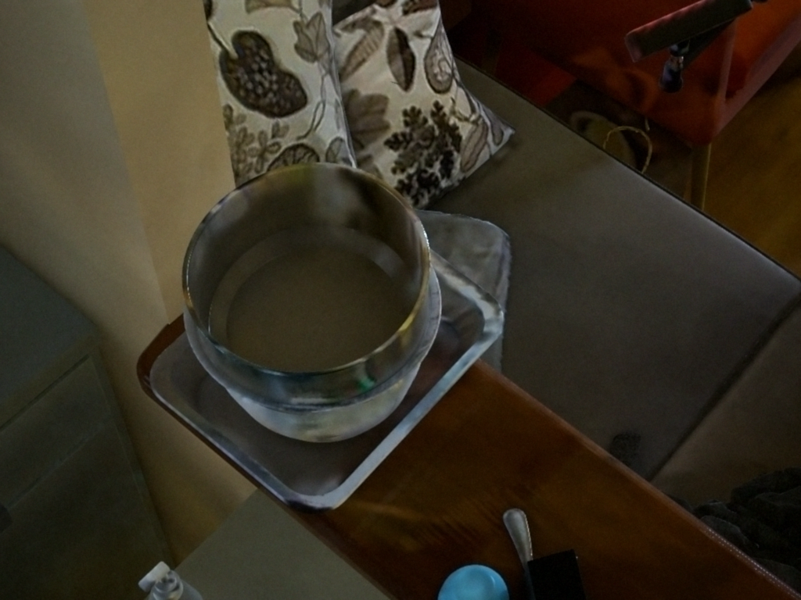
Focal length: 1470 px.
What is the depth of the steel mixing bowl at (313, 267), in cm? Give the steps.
Actual size ≈ 24.7 cm
Edge pixels: (182, 283), (428, 283)
Size in the image = 428 - 182 = 246 px
Depth = focal length * actual size / size in the image = 1470 * 24.7 / 246 = 147.6 cm
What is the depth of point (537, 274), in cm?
245.1
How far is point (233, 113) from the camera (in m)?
2.18
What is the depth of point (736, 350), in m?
2.37
